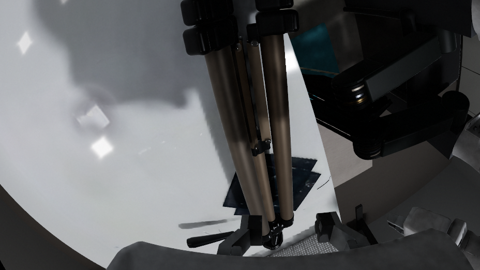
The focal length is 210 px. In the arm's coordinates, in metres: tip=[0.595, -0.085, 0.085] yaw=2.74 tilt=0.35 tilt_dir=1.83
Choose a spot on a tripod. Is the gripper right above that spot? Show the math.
Tripod: at (213, 13)
Where the gripper would land: (263, 149)
Gap right in the image ≈ -0.039 m
Gap up in the image ≈ 0.137 m
Image right, in the arm's axes = (cos(yaw), sin(yaw)) = (cos(2.74), sin(2.74)) = (-0.920, 0.391)
Image up, in the arm's axes = (-sin(yaw), cos(yaw)) = (-0.391, -0.920)
Move = gap right × image right + gap up × image up = -0.039 × (-0.920, 0.391) + 0.137 × (-0.391, -0.920) = (-0.018, -0.141) m
New position = tip + move = (0.595, -0.085) + (-0.018, -0.141) = (0.577, -0.226) m
Distance to move = √((-0.018)² + (-0.141)²) = 0.142 m
Lined up (within 0.02 m)? 0.142 ≥ 0.02, so no
